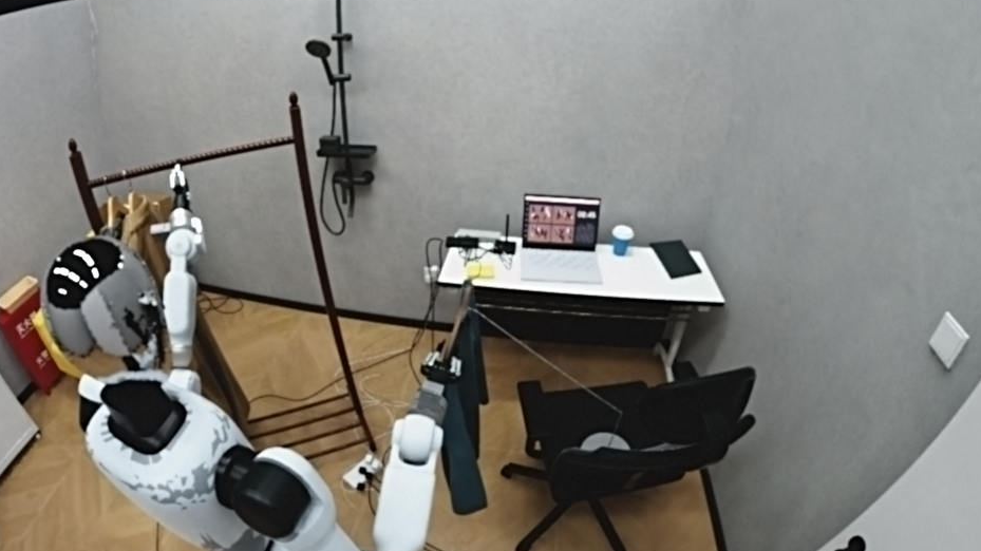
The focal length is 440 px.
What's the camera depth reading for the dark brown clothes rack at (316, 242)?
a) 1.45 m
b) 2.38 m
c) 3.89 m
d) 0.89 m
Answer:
a)
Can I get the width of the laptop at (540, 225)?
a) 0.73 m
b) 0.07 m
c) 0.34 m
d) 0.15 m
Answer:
c)
